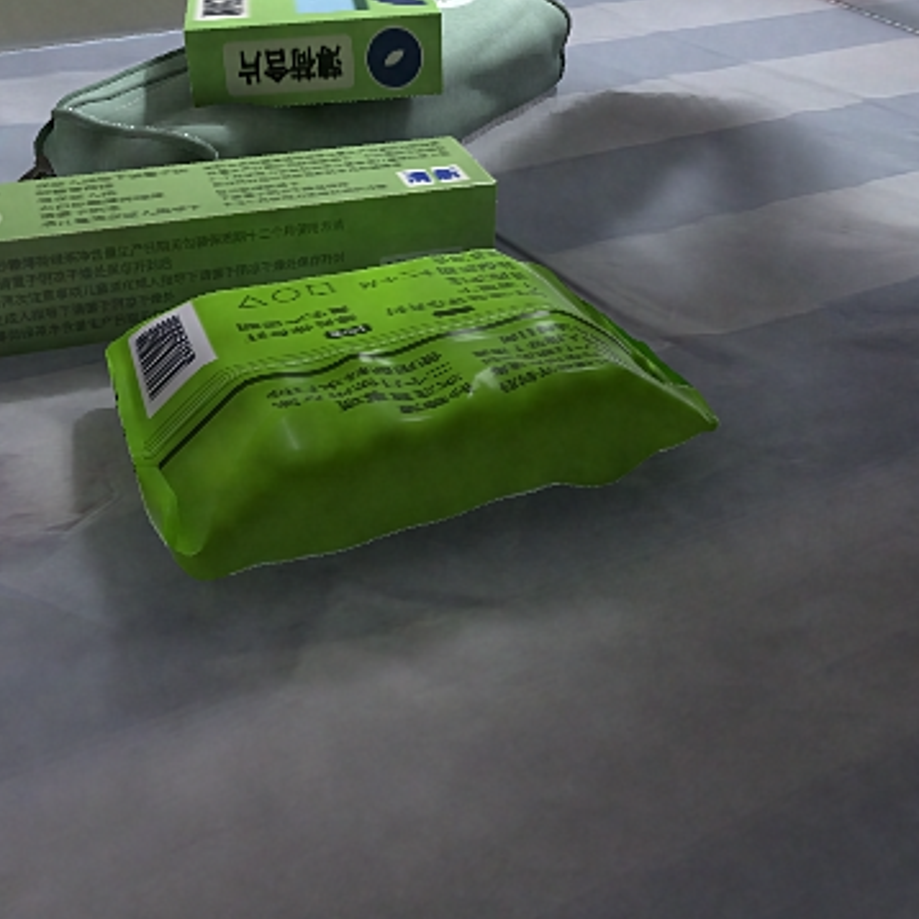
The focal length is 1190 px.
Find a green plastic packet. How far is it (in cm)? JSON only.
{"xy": [227, 424], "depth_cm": 22.8}
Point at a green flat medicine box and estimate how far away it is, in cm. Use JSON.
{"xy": [347, 1], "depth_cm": 36.2}
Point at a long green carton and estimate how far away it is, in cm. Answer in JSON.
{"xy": [304, 214], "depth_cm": 30.0}
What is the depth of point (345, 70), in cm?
35.3
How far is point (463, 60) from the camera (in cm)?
41.5
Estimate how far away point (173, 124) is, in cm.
34.1
